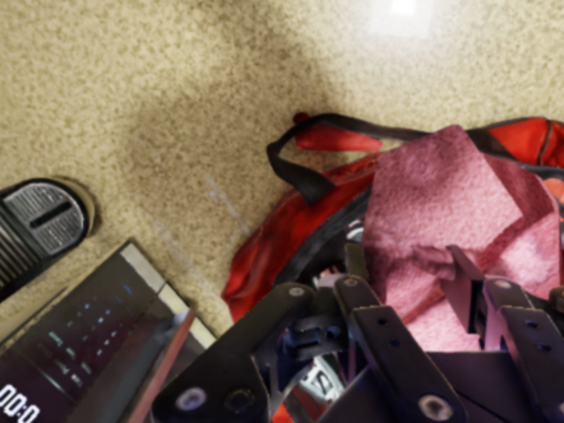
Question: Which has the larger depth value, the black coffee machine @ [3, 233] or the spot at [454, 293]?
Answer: The black coffee machine @ [3, 233]

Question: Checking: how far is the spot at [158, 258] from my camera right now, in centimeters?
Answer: 54.2 cm

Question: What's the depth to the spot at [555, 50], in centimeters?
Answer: 35.9 cm

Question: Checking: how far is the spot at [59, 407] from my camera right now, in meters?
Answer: 0.349 m

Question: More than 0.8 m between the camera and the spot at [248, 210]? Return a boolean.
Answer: False

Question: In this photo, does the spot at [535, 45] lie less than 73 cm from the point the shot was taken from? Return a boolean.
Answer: True

